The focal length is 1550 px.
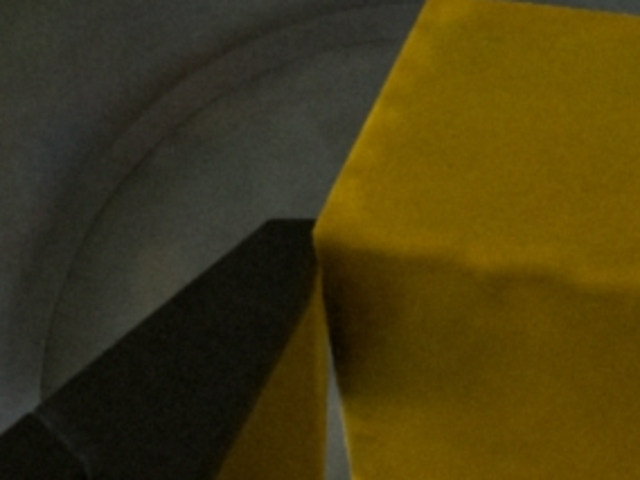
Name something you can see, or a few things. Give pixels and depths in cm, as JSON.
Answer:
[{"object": "yellow block", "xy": [593, 467], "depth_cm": 10.4}]

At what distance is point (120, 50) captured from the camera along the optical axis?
0.953 feet

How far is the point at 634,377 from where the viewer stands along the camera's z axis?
0.317 ft

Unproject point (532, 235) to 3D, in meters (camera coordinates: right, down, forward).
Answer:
(0.013, 0.000, 0.095)

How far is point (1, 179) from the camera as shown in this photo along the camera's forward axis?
0.277 meters

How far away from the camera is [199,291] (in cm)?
9.3

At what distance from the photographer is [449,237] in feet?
0.314

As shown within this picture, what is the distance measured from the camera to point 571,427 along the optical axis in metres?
0.102

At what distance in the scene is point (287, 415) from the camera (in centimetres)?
8.8

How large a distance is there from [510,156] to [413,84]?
1.0 centimetres

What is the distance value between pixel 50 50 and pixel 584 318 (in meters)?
0.195

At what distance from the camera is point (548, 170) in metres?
0.099

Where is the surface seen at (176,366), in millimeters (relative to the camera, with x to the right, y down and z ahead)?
(-7, 7, 82)
